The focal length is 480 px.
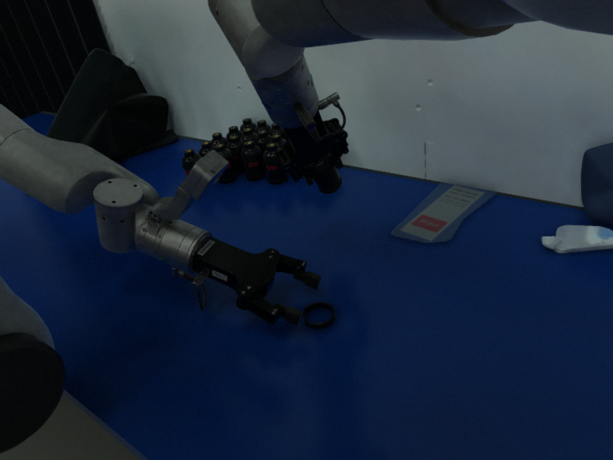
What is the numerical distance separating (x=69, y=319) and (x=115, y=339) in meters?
0.094

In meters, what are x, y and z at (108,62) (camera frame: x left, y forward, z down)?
(0.490, 1.173, -0.413)

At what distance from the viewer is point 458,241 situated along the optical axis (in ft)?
2.210

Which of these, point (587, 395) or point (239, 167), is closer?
point (587, 395)

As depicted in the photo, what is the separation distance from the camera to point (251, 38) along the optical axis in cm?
37.4

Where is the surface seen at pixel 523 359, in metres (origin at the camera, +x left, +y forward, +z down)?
(-0.223, 0.490, 0.134)

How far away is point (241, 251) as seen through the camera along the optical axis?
0.598m

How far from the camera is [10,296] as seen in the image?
432 mm

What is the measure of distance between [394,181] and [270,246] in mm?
266

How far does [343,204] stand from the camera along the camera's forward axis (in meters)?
0.807

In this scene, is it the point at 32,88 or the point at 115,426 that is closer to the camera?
the point at 115,426

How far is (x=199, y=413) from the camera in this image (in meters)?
0.492

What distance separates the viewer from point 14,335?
16.25 inches

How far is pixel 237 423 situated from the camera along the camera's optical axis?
0.475 m

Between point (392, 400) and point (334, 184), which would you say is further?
point (334, 184)

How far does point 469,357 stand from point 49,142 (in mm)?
578

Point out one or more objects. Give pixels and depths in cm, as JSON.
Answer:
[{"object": "black lamp holder", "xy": [255, 163], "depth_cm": 90.7}, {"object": "black ring", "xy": [311, 306], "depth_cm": 59.4}]

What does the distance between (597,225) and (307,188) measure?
461 millimetres
